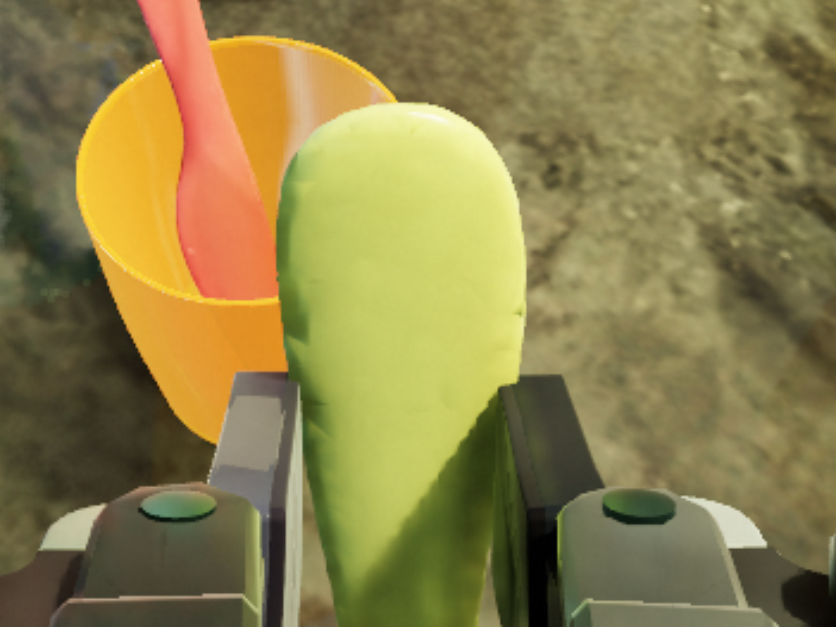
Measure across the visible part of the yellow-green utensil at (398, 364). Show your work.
Real size ≈ 2.3 cm
Opposite edges: (286, 364), (519, 364)
Size in the image = 519 − 286 = 233 px
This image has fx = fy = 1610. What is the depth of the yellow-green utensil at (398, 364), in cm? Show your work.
Distance = focal length × real size ÷ size in the image = 1610 × 2.3 ÷ 233 = 15.9 cm
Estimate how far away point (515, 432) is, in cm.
14.3
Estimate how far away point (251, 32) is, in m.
0.493
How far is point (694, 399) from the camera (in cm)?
41.4
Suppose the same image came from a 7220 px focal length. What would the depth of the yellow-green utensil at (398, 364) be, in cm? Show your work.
Distance = focal length × real size ÷ size in the image = 7220 × 2.3 ÷ 233 = 71.3 cm
